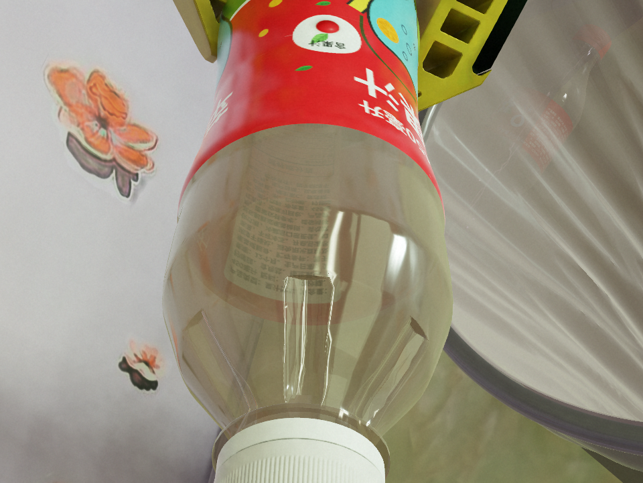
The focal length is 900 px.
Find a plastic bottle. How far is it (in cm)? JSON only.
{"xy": [324, 223], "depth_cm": 16.7}
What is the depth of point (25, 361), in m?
0.639
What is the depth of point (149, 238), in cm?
75.6
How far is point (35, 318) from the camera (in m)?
0.652
